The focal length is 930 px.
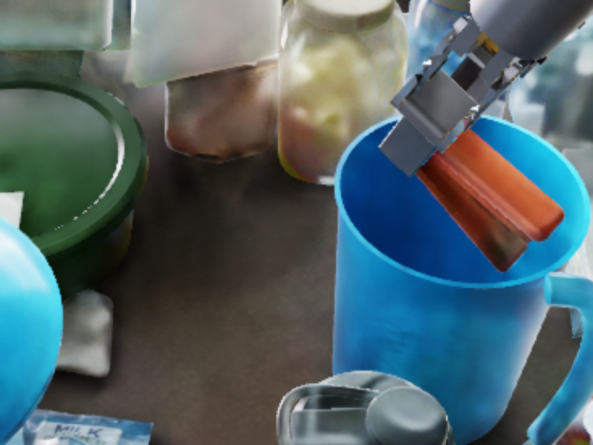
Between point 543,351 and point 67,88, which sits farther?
point 67,88

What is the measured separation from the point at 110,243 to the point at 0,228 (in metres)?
0.29

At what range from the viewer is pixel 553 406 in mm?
528

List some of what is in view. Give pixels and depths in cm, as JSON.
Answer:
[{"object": "orange stapler", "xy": [475, 191], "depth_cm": 48.7}]

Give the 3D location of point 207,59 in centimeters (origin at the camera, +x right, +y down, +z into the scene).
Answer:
(-6.7, -12.3, 69.4)

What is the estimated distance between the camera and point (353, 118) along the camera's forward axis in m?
0.69

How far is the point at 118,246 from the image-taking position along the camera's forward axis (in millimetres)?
665

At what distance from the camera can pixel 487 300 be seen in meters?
0.47

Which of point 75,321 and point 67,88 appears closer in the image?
point 75,321

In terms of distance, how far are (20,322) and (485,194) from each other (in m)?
0.25

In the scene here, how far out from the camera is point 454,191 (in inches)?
19.61

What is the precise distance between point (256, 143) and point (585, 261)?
0.25m

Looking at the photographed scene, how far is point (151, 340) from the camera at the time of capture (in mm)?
638

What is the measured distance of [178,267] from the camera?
0.69 metres

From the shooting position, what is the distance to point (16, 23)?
0.66 meters

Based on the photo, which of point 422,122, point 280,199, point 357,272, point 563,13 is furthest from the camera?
point 280,199

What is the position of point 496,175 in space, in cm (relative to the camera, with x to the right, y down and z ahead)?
(10.1, -2.4, 47.3)

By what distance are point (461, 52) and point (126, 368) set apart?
13.41 inches
